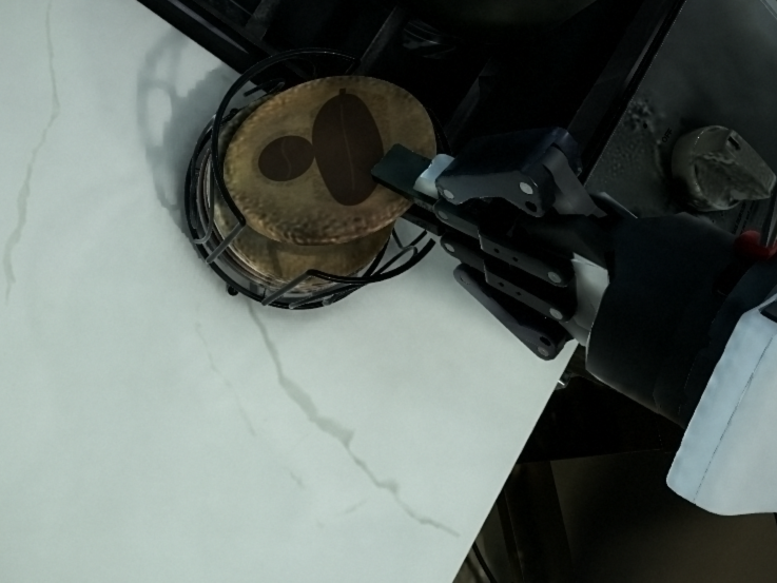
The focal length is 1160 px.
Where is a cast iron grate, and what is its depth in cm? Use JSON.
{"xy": [595, 114], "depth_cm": 65.8}
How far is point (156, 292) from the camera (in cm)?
59.8
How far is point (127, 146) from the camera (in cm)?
61.1
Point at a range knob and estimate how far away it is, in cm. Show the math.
Pixel: (710, 161)
Edges: (709, 126), (733, 207)
Size in the image = √((733 - 709)² + (207 - 126)²) = 84 px
True size ≈ 5.0 cm
Distance = focal length × true size / size in the image = 1160 × 5.0 / 84 = 69.0 cm
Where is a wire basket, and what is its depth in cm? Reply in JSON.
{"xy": [218, 120], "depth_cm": 53.9}
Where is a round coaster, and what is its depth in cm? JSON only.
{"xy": [272, 182], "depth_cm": 53.8}
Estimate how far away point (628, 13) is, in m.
0.705
